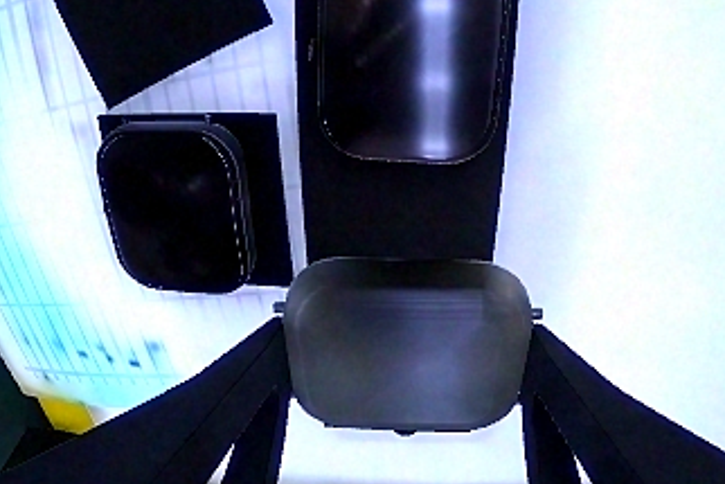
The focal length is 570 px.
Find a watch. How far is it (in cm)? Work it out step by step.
Position in the image: (363, 368)
Edges: (285, 343), (529, 350)
Apparent size = sqrt((529 - 285)^2 + (350 - 343)^2) = 244 px
Actual size: about 4.7 cm
Depth = focal length * actual size / apparent size = 570 * 4.7 / 244 = 11.0 cm
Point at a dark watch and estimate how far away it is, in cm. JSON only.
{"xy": [406, 19], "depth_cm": 11.5}
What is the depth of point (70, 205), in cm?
15.6
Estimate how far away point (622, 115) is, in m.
0.140
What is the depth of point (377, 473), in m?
0.209
